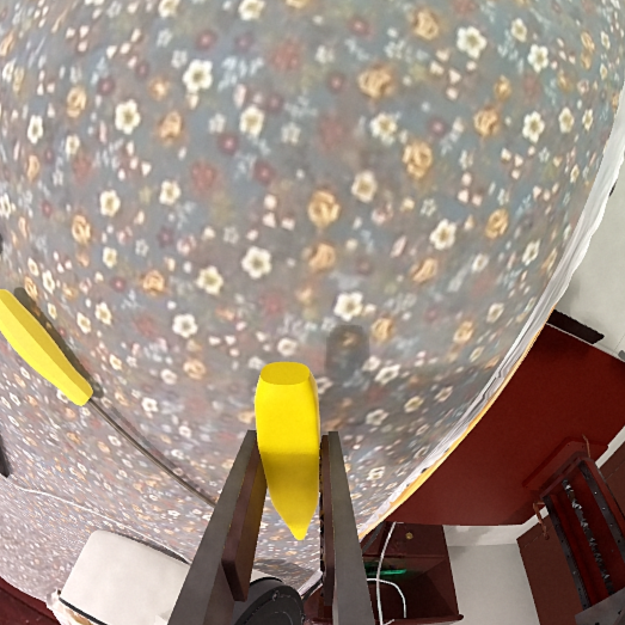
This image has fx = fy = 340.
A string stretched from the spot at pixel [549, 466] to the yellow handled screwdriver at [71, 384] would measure 82 centimeters.
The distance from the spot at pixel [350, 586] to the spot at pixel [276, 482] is 6 centimeters.
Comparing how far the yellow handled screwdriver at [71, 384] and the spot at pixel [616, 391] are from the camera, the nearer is the yellow handled screwdriver at [71, 384].
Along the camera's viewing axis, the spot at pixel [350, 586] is 5 centimeters out.
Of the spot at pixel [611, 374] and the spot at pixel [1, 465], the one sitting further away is the spot at pixel [611, 374].
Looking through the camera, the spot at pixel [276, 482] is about 10 centimeters away.
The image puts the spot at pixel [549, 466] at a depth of 55 centimeters.
